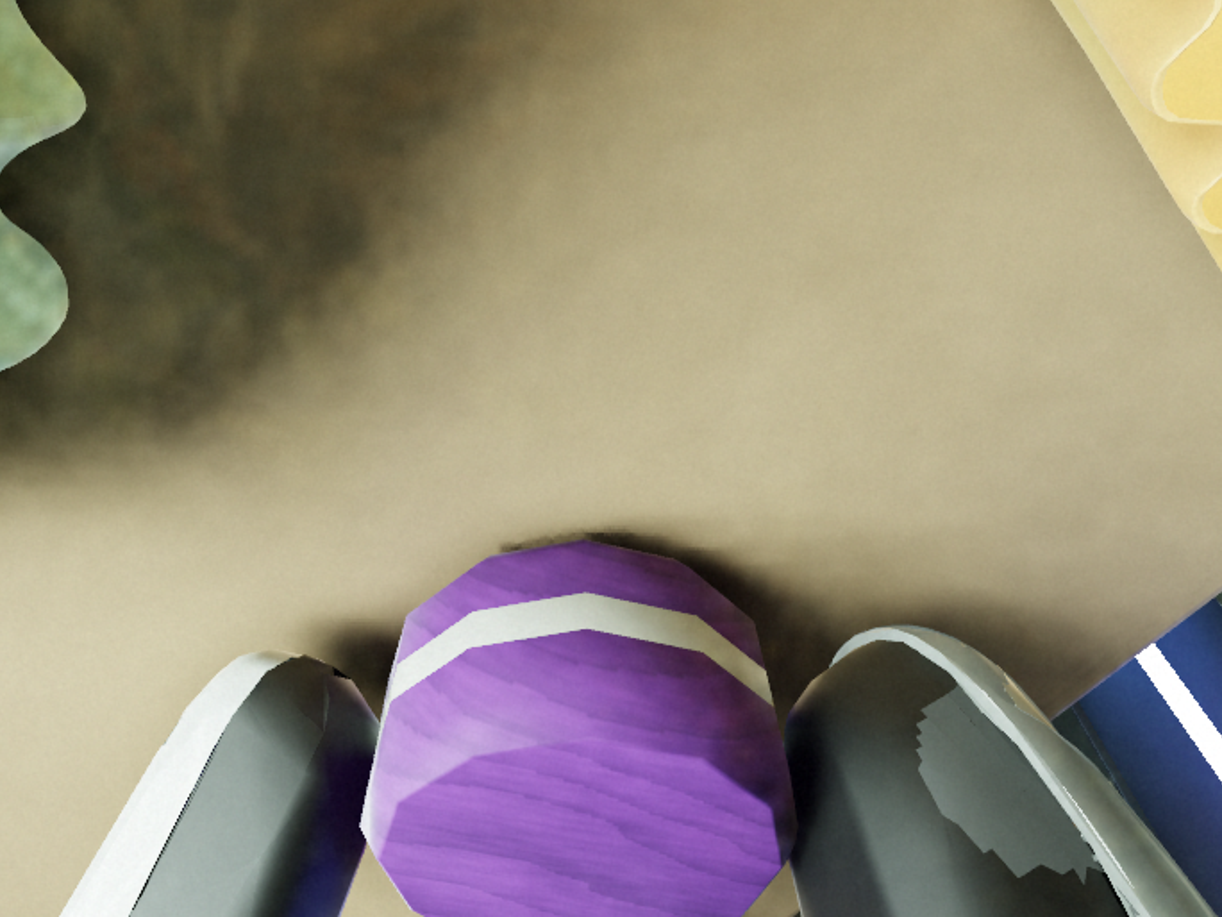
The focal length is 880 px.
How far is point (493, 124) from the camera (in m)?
0.063
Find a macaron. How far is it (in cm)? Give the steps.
Pixel: (585, 671)
Edge pixels: (380, 727), (778, 727)
Size in pixels = 778 − 380 = 398 px
Real size ≈ 3.4 cm
Depth = focal length × real size ÷ size in pixels = 880 × 3.4 ÷ 398 = 7.5 cm
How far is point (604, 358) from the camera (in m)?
0.074
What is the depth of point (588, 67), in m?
0.061
